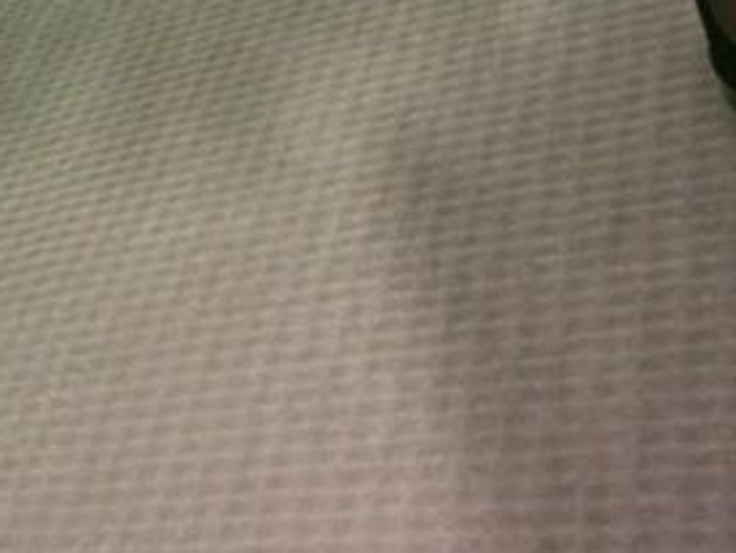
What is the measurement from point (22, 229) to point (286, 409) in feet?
0.59

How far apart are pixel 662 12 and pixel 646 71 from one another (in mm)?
30

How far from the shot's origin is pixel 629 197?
396 mm

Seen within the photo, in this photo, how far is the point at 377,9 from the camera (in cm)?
52.6

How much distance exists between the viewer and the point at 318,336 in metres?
0.41

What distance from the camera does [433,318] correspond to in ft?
1.29

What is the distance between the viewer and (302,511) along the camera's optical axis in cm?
36.0

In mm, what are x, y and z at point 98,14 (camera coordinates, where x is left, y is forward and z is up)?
(127, 623, 123)

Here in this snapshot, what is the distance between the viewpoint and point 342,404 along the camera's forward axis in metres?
0.38

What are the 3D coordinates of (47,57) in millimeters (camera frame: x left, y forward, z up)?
(149, 613, 101)

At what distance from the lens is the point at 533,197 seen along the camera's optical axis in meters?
0.41

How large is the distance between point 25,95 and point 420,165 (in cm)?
23.2

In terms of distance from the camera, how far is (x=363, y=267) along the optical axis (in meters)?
0.42

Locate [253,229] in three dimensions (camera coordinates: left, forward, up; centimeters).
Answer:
(3.9, 45.8, 1.6)

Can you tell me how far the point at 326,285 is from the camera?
42.2cm
